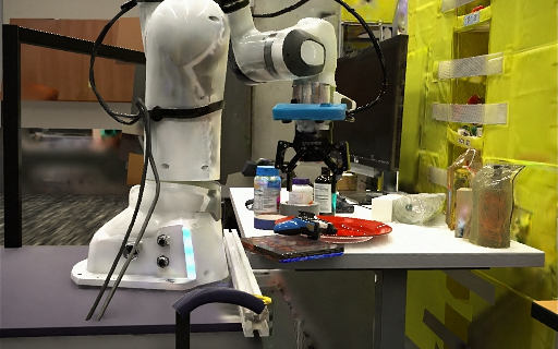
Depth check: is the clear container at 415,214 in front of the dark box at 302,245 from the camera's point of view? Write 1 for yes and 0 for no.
0
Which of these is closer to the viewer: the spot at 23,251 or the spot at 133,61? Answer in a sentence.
The spot at 23,251 is nearer the lens.
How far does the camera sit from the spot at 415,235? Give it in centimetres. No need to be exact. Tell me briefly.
131 centimetres from the camera.
